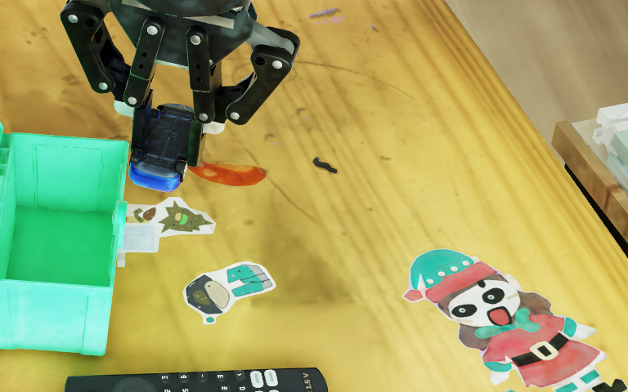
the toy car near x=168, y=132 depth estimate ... 1.21 meters
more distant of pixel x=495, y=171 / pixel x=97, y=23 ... pixel x=495, y=171
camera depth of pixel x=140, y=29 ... 1.15 meters
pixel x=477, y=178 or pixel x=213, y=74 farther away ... pixel x=477, y=178
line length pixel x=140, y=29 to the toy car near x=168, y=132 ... 0.09 meters
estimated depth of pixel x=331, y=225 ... 1.35 meters
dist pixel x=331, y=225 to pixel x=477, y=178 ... 0.12 meters
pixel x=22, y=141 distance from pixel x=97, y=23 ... 0.17 meters
